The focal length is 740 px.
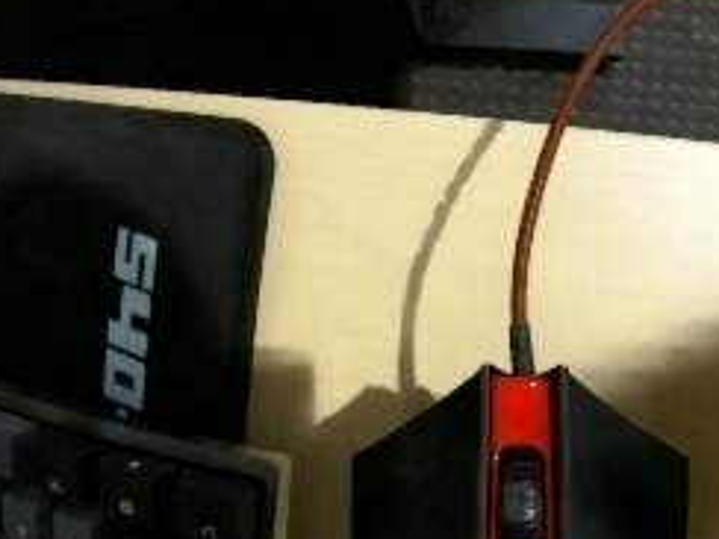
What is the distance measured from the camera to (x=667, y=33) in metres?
0.909

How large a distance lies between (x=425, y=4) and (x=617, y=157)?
75.4 centimetres

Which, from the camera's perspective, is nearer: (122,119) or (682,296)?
(682,296)

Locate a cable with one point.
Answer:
(602, 45)

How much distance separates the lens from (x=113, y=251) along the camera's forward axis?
0.229 m

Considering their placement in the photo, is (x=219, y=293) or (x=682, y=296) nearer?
(x=682, y=296)

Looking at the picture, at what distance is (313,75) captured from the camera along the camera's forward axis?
1002mm

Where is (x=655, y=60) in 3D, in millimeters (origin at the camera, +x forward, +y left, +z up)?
(913, -396, 280)

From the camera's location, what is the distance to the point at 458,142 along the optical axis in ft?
0.693

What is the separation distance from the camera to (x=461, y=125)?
21.1 centimetres

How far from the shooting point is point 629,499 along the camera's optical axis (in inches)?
5.15

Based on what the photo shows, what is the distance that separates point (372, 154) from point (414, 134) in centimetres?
1.4

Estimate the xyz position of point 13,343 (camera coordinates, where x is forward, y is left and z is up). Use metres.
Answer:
(0.237, 0.119, -0.027)

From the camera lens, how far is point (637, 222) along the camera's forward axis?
202mm

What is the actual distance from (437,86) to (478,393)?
2.866ft

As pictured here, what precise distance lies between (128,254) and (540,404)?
14.3 centimetres

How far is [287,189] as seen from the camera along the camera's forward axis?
221mm
